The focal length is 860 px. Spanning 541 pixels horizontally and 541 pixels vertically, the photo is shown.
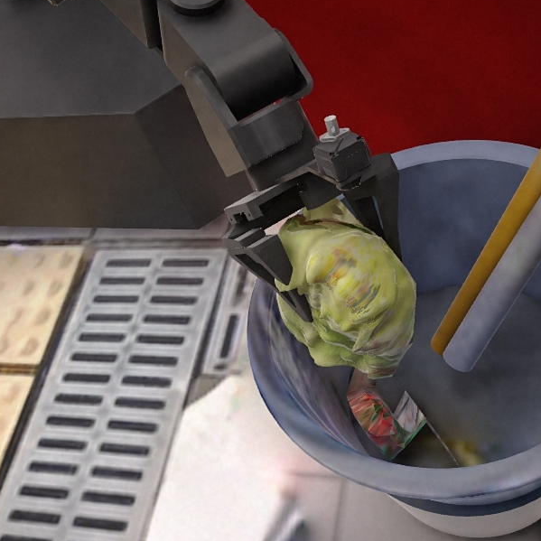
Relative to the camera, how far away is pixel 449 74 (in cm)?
78.3

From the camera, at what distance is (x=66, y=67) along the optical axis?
1.04 m

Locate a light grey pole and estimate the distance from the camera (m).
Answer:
(470, 351), 0.733 m

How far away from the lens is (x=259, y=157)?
595mm

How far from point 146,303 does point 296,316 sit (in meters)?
0.50

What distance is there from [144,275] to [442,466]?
0.53 meters

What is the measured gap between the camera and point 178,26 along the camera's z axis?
0.60 m

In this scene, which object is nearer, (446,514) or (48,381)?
(446,514)

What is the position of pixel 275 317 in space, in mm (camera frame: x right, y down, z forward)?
(5, 40, 727)

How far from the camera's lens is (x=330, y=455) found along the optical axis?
0.63m

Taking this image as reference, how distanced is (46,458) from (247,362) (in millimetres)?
263

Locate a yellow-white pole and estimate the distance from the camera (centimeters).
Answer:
(536, 177), 65.9 centimeters

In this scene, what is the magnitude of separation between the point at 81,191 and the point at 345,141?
0.64 m

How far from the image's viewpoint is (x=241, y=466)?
94.1cm

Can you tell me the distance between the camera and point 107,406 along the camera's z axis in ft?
3.40

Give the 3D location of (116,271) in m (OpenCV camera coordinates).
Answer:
(-0.209, 0.001, 1.166)

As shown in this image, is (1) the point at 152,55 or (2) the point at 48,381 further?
(2) the point at 48,381

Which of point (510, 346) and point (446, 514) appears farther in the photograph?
point (510, 346)

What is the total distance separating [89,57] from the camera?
1040 millimetres
